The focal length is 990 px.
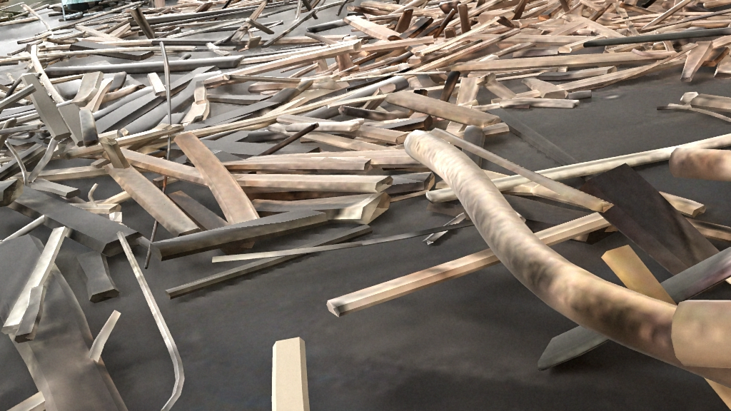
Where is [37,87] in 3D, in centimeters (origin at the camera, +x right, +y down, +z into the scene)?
(-10.4, -3.7, 31.3)

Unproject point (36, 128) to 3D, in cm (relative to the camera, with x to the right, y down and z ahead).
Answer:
(-10.2, -2.4, 30.7)

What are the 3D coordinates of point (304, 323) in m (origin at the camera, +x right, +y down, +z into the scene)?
(-0.014, 0.026, 0.219)

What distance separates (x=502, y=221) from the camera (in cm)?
16.6

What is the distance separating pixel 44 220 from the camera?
0.992ft

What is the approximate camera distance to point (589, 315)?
13.5 cm

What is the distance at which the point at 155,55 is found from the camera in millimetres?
652

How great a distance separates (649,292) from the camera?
0.14 metres

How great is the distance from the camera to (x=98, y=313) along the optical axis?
0.798 ft

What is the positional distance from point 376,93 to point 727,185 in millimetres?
158

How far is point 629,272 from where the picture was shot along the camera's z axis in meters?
0.14

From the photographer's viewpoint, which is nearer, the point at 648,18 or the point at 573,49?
the point at 573,49

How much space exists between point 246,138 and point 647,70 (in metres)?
0.15

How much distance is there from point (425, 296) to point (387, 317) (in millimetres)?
12

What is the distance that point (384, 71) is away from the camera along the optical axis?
464mm

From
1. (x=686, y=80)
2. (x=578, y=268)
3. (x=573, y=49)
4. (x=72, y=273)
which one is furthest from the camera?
(x=573, y=49)

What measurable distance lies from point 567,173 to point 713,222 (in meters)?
0.05

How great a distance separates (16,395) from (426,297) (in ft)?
0.30

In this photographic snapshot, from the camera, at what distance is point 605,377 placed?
0.579 feet

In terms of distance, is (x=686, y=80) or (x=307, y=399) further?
(x=686, y=80)

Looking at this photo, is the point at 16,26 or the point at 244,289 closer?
the point at 244,289

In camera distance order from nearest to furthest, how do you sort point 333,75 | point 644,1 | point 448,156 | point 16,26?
point 448,156, point 333,75, point 644,1, point 16,26

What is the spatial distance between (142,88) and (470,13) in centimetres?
18.1
